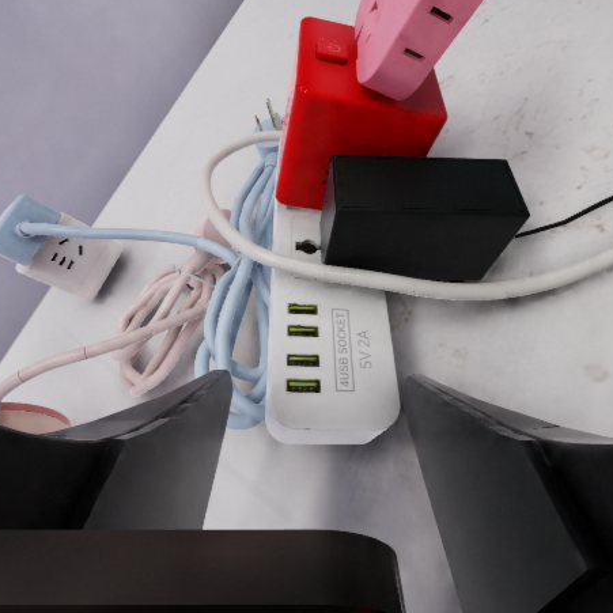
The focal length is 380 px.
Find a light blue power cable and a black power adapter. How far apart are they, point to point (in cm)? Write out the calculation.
Light blue power cable: at (129, 234), depth ≈ 23.0 cm
Black power adapter: at (404, 226), depth ≈ 14.1 cm
Offset in the image plane ≈ 14.2 cm
Depth offset = 23.0 − 14.1 = 8.9 cm
Straight-line distance = √(offset in the image plane² + depth offset²) = √(14.2² + 8.9²) = 16.8 cm
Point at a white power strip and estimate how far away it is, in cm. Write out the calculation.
Location: (339, 321)
Edge pixels: (268, 355), (394, 361)
Size in pixels = √((394 − 268)² + (361 − 355)²) = 126 px
Physical size ≈ 5.0 cm
Distance from the camera = focal length × physical size ÷ size in pixels = 380 × 5.0 ÷ 126 = 15.1 cm
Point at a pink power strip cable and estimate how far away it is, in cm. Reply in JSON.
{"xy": [177, 321], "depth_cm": 22.1}
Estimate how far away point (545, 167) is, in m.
0.183
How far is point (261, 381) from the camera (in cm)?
19.0
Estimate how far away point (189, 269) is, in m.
0.240
